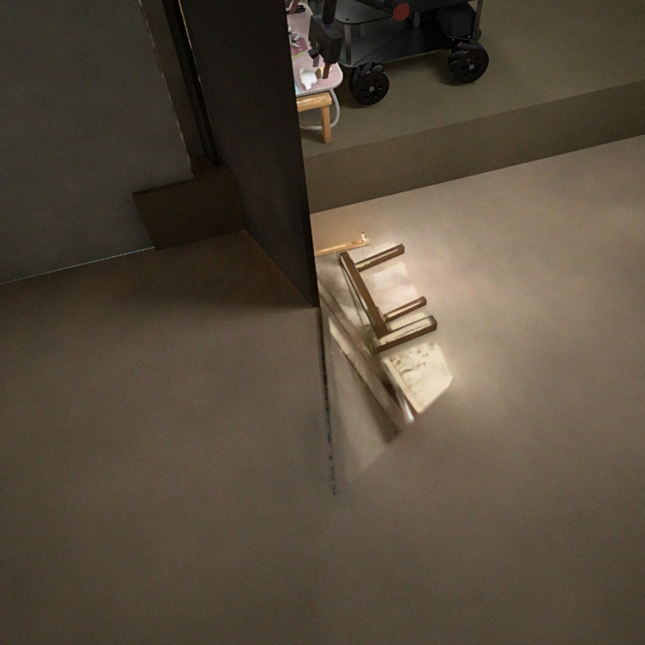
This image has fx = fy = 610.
The camera's distance to the dark door at x=264, y=148 comes out to 5.9 ft.
A string stretched from the dark door at x=264, y=148 to pixel x=7, y=212 would measure 3.3 ft.
The vector from pixel x=98, y=155 to pixel x=437, y=11 has a length of 4.7 ft.
In camera coordinates, pixel x=149, y=109 has a depth of 6.4 ft.
The camera sees pixel x=70, y=264 at a depth of 7.8 ft.
